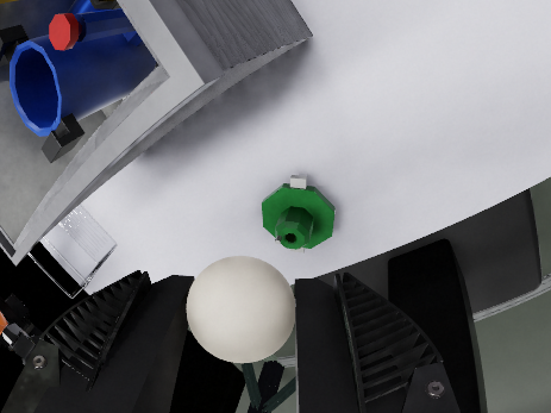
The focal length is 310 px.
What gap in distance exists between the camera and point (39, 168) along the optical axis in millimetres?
181

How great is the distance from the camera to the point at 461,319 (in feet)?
1.365

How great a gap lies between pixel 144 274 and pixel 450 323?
492mm

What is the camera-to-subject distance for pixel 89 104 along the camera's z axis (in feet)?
0.523

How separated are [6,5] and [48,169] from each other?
12.3 cm

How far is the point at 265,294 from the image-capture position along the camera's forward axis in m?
0.094

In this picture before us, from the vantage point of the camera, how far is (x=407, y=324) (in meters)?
0.080

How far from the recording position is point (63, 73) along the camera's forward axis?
128mm

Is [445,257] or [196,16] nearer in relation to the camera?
[196,16]

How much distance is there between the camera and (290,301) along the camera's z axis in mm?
101

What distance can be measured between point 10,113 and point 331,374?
0.849 feet

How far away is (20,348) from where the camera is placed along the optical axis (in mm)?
247

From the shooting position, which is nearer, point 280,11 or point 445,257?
point 280,11

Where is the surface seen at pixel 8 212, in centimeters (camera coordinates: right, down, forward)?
(-17.9, 0.7, 15.3)

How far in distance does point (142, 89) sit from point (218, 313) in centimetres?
6.7

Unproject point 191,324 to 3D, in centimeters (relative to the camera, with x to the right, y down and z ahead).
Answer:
(-2.9, 4.0, 9.7)

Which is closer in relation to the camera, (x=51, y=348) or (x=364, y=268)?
(x=51, y=348)
